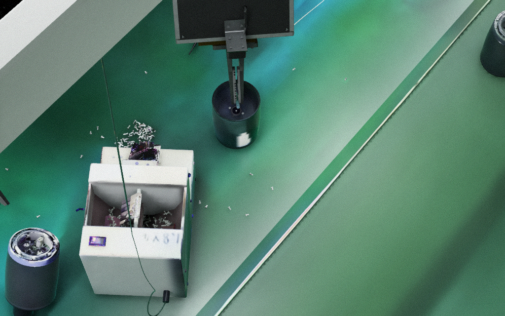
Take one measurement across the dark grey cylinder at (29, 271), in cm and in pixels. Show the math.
Physical span ≈ 7.0 cm
Opposite edges: (5, 271), (58, 272)
Span in pixels = √((58 - 5)² + (272 - 271)²) = 53 px
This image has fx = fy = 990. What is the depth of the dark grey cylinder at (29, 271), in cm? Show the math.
Distance from the camera = focal length × physical span / span in pixels = 990 × 7.0 / 53 = 130.8 cm
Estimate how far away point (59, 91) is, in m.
0.589
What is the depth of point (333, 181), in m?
1.469
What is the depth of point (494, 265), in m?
1.412
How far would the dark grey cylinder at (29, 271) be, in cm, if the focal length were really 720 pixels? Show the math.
Distance from the camera = focal length × physical span / span in pixels = 720 × 7.0 / 53 = 95.1 cm
